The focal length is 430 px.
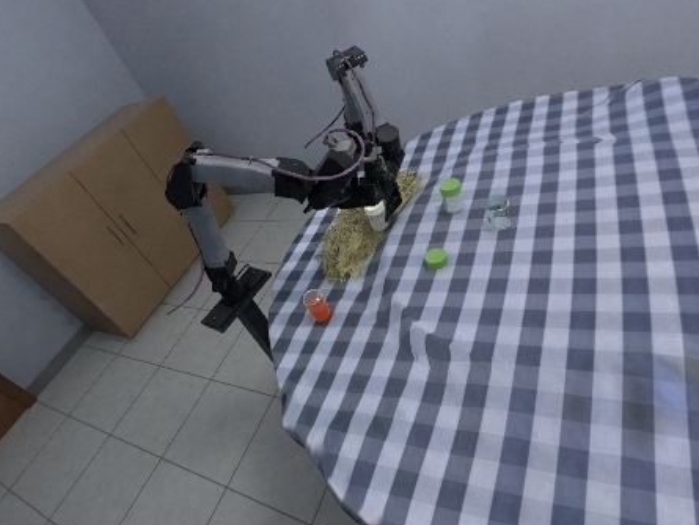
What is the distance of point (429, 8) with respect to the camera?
1974 millimetres

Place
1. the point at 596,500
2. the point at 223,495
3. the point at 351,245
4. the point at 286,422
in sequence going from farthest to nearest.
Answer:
the point at 223,495 → the point at 351,245 → the point at 286,422 → the point at 596,500

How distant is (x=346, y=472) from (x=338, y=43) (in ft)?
6.866

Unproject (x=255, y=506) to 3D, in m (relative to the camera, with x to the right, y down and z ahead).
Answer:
(-0.351, 0.897, 1.542)

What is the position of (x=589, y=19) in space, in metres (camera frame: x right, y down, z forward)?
(0.946, -0.964, 1.812)

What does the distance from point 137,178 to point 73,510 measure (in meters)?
1.715

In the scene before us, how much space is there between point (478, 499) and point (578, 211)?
65.3 cm

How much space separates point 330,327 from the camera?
103.3cm

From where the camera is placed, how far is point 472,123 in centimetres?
148.0

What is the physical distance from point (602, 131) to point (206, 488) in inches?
71.19

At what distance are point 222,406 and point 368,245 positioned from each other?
3.920ft

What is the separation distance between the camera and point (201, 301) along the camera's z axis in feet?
8.379

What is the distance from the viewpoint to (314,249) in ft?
4.187

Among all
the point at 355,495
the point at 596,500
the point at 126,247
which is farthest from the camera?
the point at 126,247

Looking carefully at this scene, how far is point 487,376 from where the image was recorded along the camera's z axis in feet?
2.617

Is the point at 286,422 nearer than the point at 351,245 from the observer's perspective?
Yes

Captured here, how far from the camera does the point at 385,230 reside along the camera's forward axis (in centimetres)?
121.6

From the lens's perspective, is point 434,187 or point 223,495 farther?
point 223,495

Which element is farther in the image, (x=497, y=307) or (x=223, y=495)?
(x=223, y=495)

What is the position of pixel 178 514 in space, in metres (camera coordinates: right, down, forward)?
(-0.671, 0.982, 1.611)

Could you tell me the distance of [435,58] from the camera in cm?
212.4

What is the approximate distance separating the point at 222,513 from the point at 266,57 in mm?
2276

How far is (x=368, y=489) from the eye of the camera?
0.746 metres
